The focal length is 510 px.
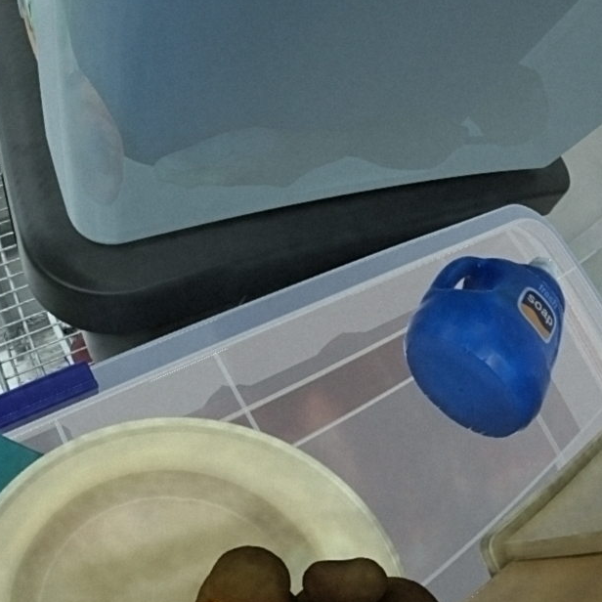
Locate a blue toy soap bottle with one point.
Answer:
(479, 371)

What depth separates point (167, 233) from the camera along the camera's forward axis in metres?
0.28

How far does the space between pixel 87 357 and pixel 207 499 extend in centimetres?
80.7

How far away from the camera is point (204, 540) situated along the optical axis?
16.7 centimetres

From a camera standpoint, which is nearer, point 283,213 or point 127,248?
point 127,248

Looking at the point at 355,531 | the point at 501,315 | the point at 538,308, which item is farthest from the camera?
the point at 538,308

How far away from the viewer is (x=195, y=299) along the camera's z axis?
0.30 metres

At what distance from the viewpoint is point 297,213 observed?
31.8 centimetres

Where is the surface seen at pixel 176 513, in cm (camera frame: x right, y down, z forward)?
(-4.5, 7.7, 16.9)

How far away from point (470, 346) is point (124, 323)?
0.19 meters

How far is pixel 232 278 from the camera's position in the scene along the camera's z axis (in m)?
0.30

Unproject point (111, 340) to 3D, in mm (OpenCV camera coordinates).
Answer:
(-154, 31, 393)

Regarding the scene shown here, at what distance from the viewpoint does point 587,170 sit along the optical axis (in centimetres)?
94.5

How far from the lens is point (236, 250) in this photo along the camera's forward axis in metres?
0.29

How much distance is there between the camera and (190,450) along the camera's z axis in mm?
147

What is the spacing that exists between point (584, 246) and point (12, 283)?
1.09 m

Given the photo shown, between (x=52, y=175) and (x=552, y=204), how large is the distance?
1.581 ft

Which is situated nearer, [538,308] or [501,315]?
[501,315]
